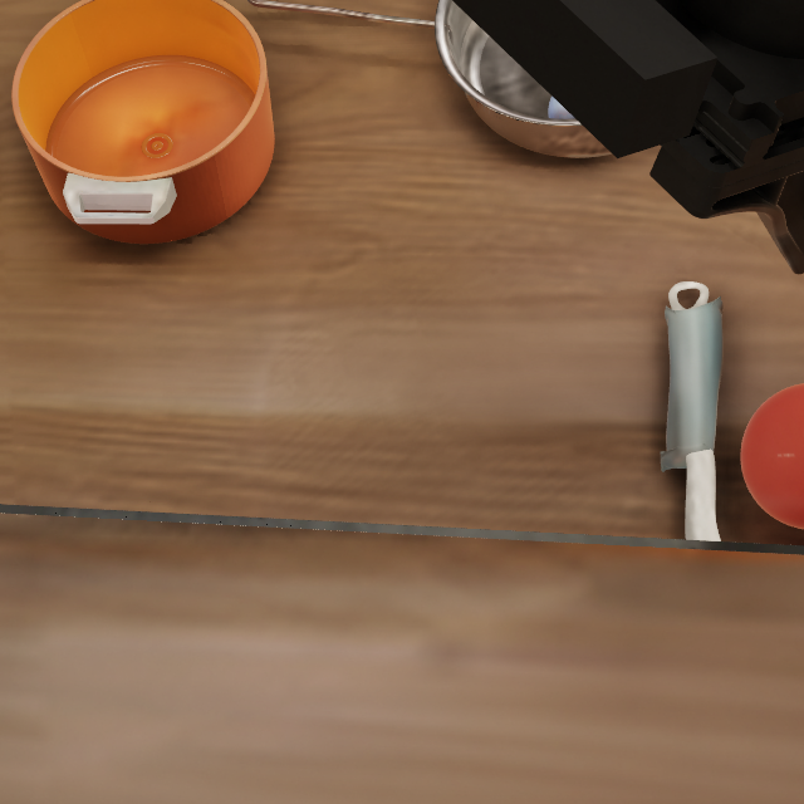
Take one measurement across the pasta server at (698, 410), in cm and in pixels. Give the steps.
Real span ≈ 1.6 cm
Edge pixels: (668, 410), (717, 411)
Span in the image = sqrt((717 - 668)^2 + (411 - 410)^2) = 49 px
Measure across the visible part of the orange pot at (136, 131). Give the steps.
Real span ≈ 8.5 cm
Edge pixels: (16, 121), (272, 121)
Span in the image = 272 - 16 = 256 px
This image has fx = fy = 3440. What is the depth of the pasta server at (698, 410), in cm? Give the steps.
Depth = focal length * real span / span in the image = 3440 * 1.6 / 49 = 112.3 cm
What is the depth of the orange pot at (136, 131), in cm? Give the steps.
Depth = focal length * real span / span in the image = 3440 * 8.5 / 256 = 114.2 cm
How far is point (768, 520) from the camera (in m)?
1.082
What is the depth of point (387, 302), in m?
1.138
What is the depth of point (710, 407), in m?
1.095
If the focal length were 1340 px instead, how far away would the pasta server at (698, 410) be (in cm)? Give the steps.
Depth = focal length * real span / span in the image = 1340 * 1.6 / 49 = 43.8 cm
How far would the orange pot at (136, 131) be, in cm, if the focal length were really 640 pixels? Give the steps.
Depth = focal length * real span / span in the image = 640 * 8.5 / 256 = 21.2 cm
